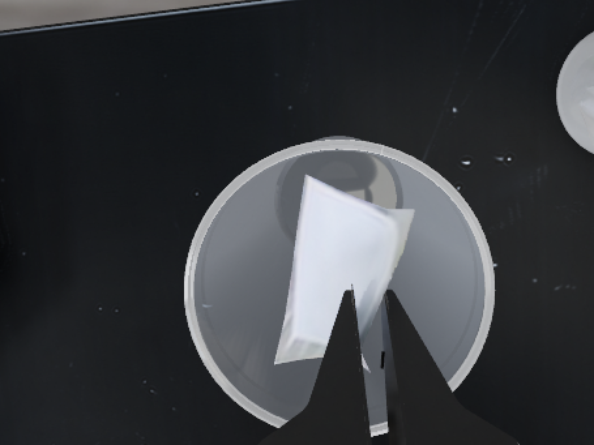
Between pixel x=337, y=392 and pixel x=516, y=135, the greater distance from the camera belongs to pixel x=516, y=135.
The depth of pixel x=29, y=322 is 0.279 m.
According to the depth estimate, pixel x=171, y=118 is 0.249 m from the camera.
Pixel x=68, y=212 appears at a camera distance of 0.264 m.
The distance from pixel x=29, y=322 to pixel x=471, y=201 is 0.222 m.
